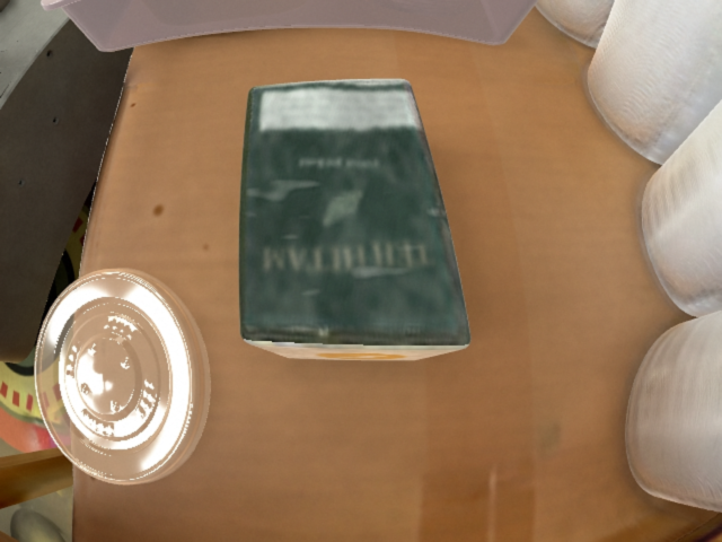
Estimate depth: the clear plastic cup lid seen at (134, 330).
127 millimeters
the depth at the tea packet seen at (316, 246)?
82 millimeters
Of the spot at pixel (665, 261) and the spot at pixel (241, 291), which lies nearer to the camera?
the spot at pixel (241, 291)
Depth reading at the spot at pixel (646, 156)?
160 millimeters
Which is nearest the camera out of the spot at pixel (419, 297) and the spot at pixel (649, 185)?
the spot at pixel (419, 297)
camera to the spot at pixel (685, 98) distance pls
112 millimeters
Tell me the distance between the camera and the spot at pixel (283, 141).
89 millimeters
